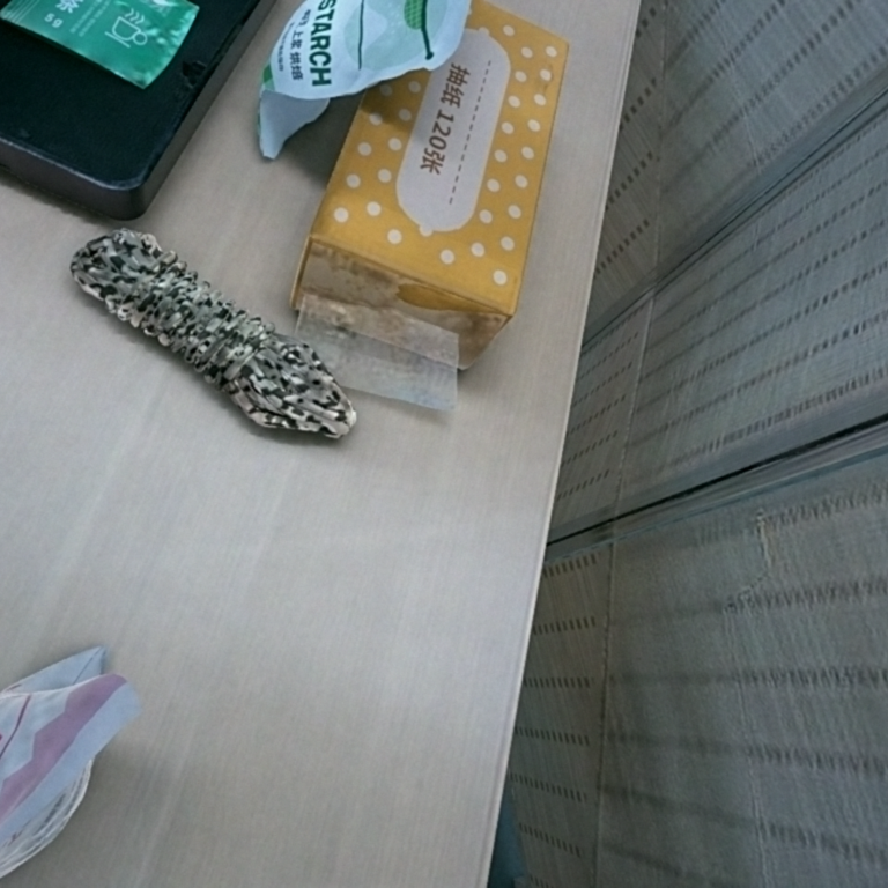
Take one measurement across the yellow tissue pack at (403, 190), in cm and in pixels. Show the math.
Actual size ≈ 12.9 cm
Edges: (333, 173), (533, 223)
Size in the image = sqrt((533 - 333)^2 + (223 - 173)^2) = 206 px
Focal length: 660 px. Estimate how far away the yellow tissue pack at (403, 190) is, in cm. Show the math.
Depth = focal length * actual size / size in the image = 660 * 12.9 / 206 = 41.3 cm
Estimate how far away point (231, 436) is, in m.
0.396
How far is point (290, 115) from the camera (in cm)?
47.3
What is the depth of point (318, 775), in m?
0.351
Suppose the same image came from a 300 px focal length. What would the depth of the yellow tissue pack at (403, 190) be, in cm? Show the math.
Depth = focal length * actual size / size in the image = 300 * 12.9 / 206 = 18.8 cm
